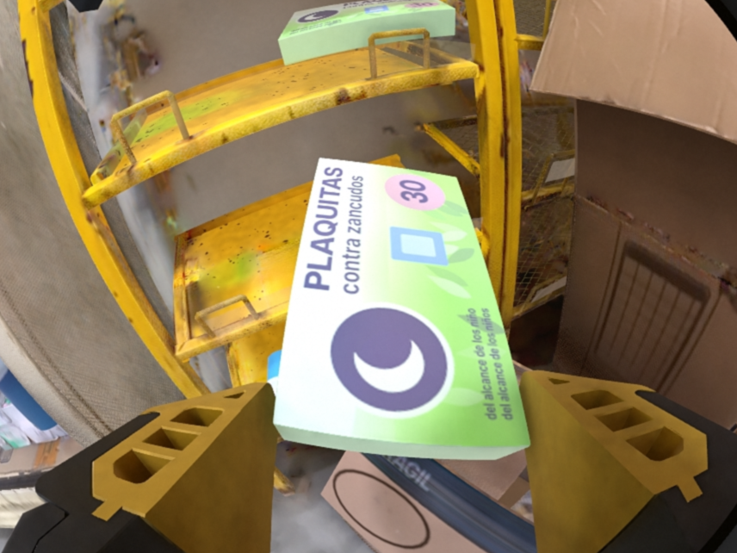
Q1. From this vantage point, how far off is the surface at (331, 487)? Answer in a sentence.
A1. The camera sees the surface at (331, 487) at a depth of 244 mm.

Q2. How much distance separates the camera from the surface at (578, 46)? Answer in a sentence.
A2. The surface at (578, 46) is at a depth of 179 mm.

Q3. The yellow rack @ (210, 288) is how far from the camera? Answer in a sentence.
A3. From the lens, the yellow rack @ (210, 288) is about 317 mm away.

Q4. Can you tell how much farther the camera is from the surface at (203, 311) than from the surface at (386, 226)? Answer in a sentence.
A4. Taking the surface at (386, 226) as the reference, the surface at (203, 311) is farther away by 110 mm.

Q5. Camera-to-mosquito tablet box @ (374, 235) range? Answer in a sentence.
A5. The camera is separated from the mosquito tablet box @ (374, 235) by 127 mm.

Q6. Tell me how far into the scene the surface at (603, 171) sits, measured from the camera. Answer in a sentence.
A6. The distance between the lens and the surface at (603, 171) is 248 mm.

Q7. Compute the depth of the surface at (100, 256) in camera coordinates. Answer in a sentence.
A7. In this image, the depth of the surface at (100, 256) is roughly 194 mm.

